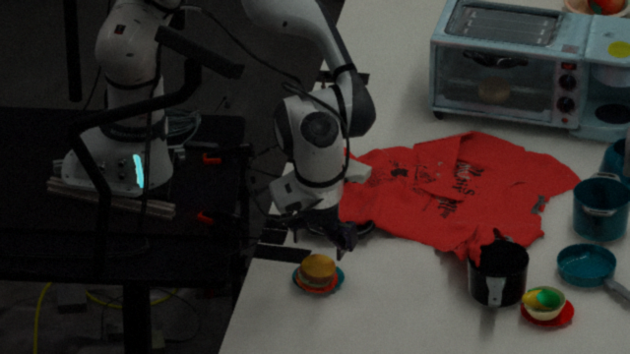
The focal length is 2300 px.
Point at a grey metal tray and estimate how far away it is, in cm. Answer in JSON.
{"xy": [525, 24], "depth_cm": 479.2}
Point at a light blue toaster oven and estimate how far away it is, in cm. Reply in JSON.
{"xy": [529, 89], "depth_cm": 473.7}
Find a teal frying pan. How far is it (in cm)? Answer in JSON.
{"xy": [578, 273], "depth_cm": 439.2}
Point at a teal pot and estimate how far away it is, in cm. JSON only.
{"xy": [604, 218], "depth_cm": 444.1}
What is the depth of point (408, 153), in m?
4.722
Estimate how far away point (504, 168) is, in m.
4.683
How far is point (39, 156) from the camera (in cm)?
474.1
